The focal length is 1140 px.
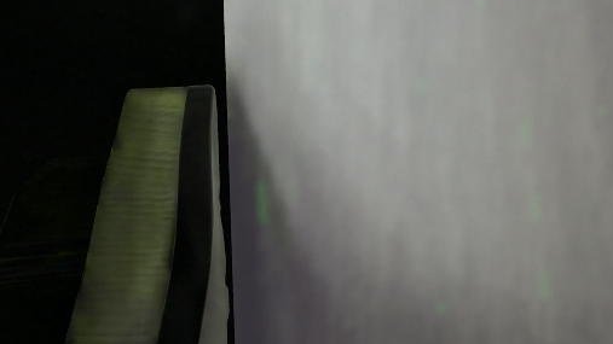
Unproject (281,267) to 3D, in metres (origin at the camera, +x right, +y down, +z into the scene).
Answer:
(-0.002, 0.006, 0.071)

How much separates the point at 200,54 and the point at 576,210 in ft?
0.426

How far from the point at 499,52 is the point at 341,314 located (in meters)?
0.018

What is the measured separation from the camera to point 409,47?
0.229ft

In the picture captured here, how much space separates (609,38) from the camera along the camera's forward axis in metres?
0.068

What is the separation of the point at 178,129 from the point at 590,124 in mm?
27

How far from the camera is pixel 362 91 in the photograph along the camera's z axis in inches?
2.76

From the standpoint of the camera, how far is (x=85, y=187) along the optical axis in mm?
76

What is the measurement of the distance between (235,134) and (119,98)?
3.96 inches

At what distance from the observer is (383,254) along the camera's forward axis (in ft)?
0.213

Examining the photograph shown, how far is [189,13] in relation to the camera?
18.9cm

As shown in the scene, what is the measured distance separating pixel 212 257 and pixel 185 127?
0.048 feet

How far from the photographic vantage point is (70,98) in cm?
17.7

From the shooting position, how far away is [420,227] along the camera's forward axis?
0.212ft

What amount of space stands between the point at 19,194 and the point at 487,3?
0.033 m

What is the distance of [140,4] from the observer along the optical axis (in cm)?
18.8

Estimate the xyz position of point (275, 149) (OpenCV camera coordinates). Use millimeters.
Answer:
(-2, -2, 74)

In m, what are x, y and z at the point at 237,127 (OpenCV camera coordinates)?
(-0.005, -0.003, 0.081)
